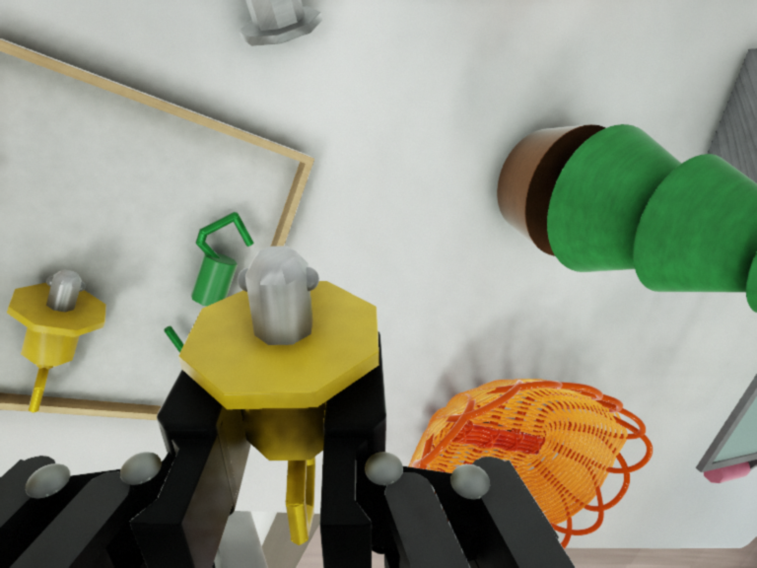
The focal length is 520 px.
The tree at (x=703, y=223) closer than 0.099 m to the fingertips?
no
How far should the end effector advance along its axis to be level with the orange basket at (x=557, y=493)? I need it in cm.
Ignoring sideways offset, the orange basket at (x=557, y=493) is ahead of the fingertips along the gripper's pointing direction by 15.6 cm.
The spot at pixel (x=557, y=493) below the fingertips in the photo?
Yes.
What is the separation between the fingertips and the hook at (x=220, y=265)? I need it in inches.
The hook at (x=220, y=265) sits 4.5 in from the gripper's fingertips.
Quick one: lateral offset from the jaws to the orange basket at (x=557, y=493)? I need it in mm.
The lateral shift required before the jaws line up with the orange basket at (x=557, y=493) is 135 mm right.
